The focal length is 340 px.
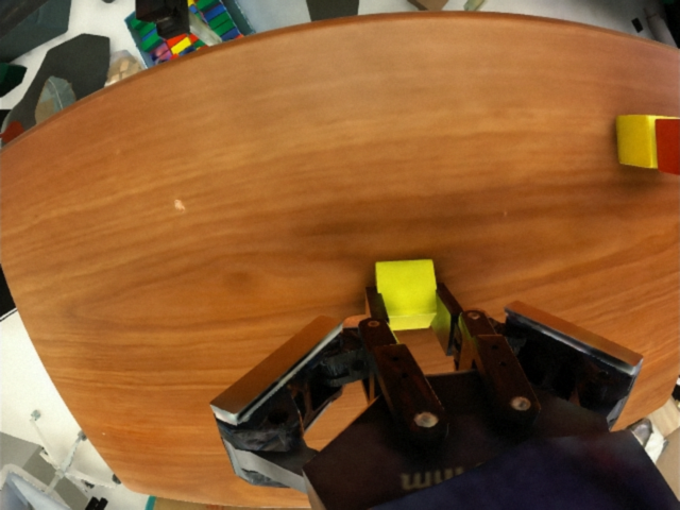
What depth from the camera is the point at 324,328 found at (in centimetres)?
11.7

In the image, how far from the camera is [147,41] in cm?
70.1

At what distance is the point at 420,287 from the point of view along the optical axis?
160 mm

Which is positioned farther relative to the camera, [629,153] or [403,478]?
[629,153]

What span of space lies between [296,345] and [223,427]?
0.037 m

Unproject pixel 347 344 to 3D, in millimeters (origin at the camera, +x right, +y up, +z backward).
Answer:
(3, -33, -123)

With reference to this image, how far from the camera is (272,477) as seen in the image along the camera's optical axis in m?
0.077

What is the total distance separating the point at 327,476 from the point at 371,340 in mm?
56

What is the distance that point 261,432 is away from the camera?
75mm

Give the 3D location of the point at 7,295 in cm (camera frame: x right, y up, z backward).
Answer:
(-109.5, -13.5, -72.6)

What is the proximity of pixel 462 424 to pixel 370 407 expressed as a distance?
0.026 metres

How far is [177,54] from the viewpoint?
2.412 feet

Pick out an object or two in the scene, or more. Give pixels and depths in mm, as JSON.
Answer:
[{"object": "yellow triangle block", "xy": [400, 291], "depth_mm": 159}, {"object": "yellow rectangular block", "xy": [640, 130], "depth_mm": 122}, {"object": "chair", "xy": [83, 436], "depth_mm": 1210}]

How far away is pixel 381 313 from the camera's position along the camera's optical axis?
0.139m

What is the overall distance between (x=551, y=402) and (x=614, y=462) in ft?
0.155

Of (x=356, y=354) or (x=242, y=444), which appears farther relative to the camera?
(x=356, y=354)

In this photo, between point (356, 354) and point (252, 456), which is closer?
point (252, 456)

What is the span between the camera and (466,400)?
0.276 ft
